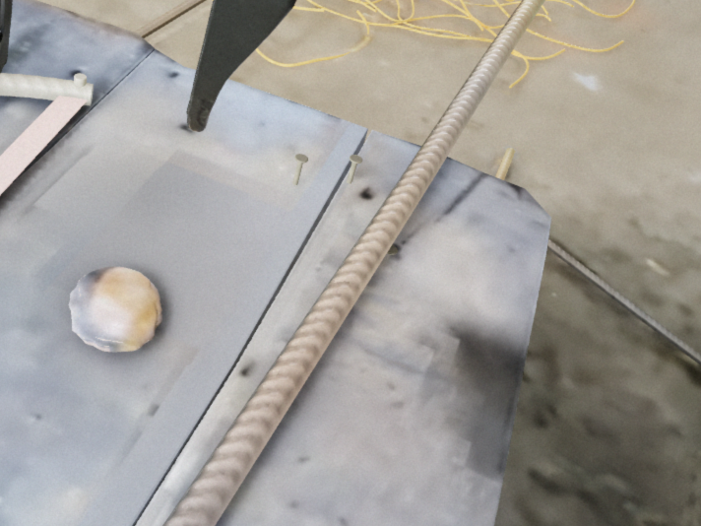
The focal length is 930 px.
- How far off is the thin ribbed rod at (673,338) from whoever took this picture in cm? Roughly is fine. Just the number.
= 119
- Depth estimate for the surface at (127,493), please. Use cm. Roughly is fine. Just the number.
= 29
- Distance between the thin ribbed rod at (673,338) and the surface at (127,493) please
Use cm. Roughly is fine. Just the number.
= 101
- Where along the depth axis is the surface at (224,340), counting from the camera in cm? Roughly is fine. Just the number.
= 35
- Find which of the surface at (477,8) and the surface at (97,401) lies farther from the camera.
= surface at (477,8)
